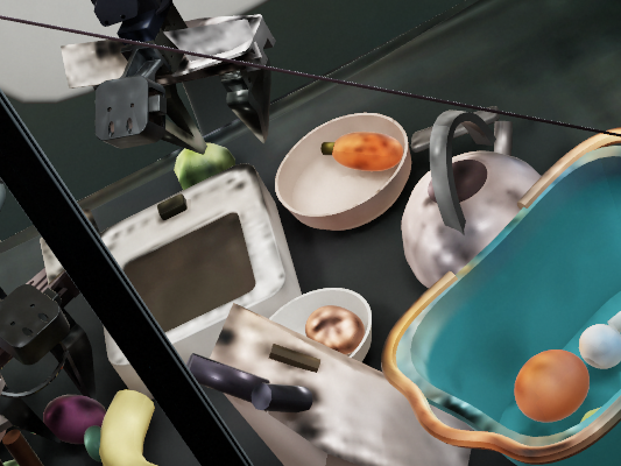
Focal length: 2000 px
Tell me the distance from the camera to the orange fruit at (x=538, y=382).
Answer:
4.5 ft
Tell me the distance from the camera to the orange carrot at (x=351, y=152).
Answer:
5.5 ft
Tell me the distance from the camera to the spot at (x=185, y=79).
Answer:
5.1 ft
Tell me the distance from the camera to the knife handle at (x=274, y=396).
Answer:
4.4 ft
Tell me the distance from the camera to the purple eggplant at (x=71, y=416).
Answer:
5.2 ft
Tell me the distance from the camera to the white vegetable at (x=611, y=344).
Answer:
4.6 ft
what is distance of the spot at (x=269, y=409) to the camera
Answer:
4.4 ft
